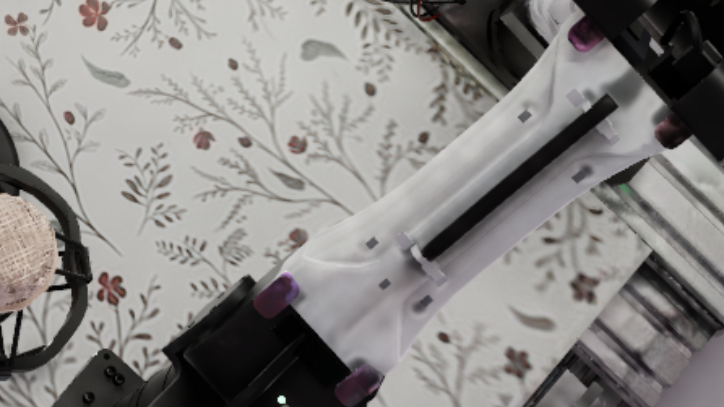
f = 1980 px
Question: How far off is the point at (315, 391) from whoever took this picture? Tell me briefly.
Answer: 84.8 centimetres.

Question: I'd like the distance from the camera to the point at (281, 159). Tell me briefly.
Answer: Around 118.3 centimetres.

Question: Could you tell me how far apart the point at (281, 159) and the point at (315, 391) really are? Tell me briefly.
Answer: Roughly 35.3 centimetres in a straight line.

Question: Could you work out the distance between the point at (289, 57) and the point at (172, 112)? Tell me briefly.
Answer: Around 8.0 centimetres, point to point.

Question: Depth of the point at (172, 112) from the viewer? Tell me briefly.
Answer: 117.0 centimetres or so.

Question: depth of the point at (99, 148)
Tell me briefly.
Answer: Roughly 115.7 centimetres.

